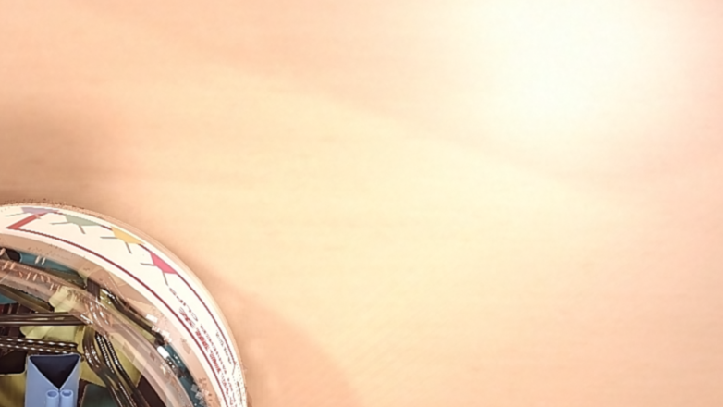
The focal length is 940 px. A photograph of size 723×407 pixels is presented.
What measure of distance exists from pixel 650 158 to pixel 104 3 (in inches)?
5.23

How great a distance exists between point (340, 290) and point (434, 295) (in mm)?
23

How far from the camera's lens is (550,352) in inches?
9.14

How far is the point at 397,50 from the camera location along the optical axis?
221 mm

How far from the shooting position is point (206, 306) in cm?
20.9

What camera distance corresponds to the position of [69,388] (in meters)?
0.20

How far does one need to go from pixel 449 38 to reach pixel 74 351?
111 millimetres

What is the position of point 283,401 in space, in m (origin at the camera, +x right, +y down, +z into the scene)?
(-0.019, 0.049, 0.230)

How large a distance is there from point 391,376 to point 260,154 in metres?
0.06

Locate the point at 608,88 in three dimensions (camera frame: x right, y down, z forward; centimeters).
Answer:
(5.8, -2.7, 22.5)

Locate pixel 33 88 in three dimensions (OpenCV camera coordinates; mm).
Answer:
(-76, -27, 217)

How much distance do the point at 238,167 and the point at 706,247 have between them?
11.4cm

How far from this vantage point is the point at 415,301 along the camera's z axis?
0.750 ft

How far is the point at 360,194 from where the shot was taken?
0.23 metres

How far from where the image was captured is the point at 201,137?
0.22 meters

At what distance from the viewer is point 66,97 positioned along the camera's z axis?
0.714ft

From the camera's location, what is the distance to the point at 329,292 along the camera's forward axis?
0.23 meters

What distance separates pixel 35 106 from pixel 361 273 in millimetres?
86
